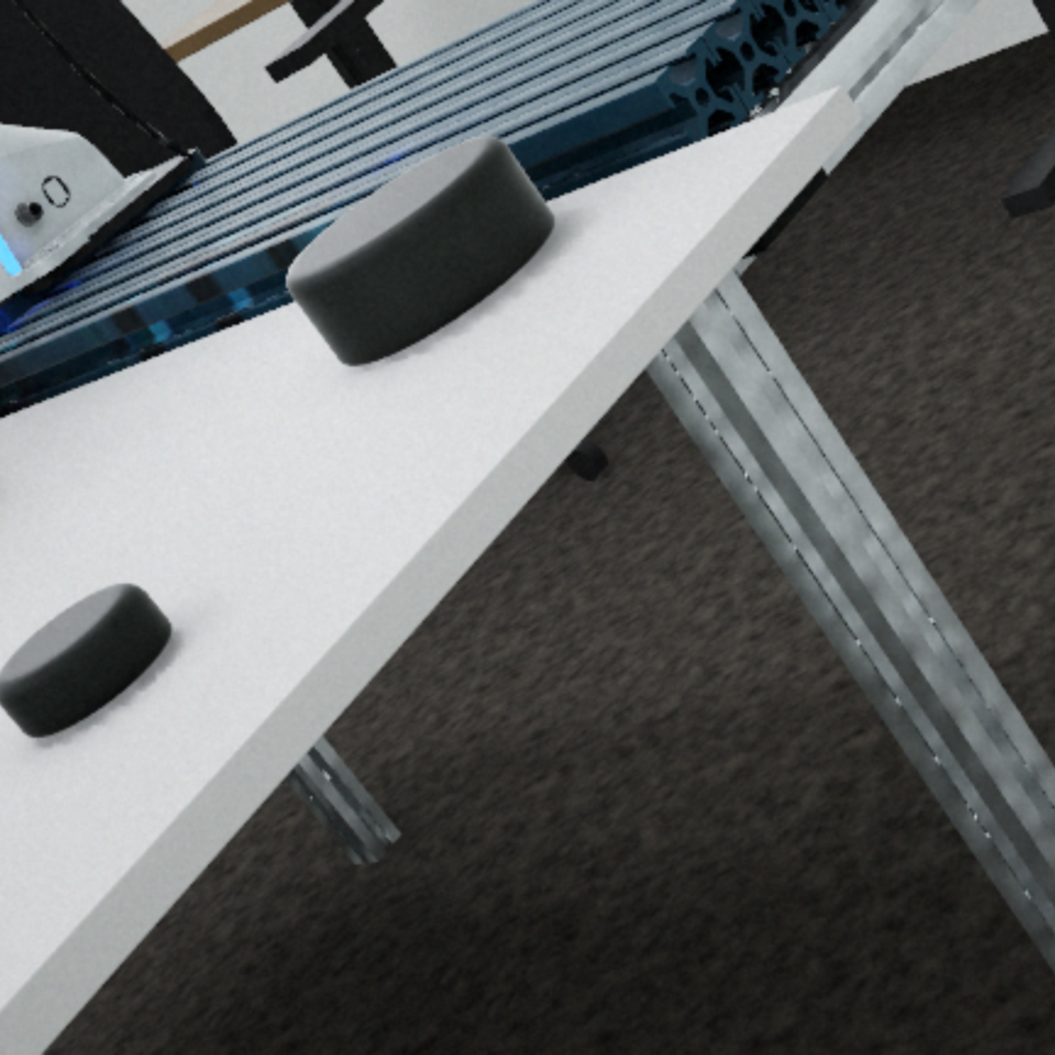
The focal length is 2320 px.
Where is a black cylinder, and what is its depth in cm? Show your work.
Pixel: (421, 279)
Edge pixels: (315, 327), (527, 175)
Apparent span = √((527 − 315)² + (327 − 175)²) = 261 px
Real span ≈ 12.1 cm
Depth = focal length × real span ÷ apparent span = 2320 × 12.1 ÷ 261 = 107.6 cm
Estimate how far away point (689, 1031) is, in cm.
190.6
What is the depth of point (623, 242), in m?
1.007
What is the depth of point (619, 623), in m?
2.707
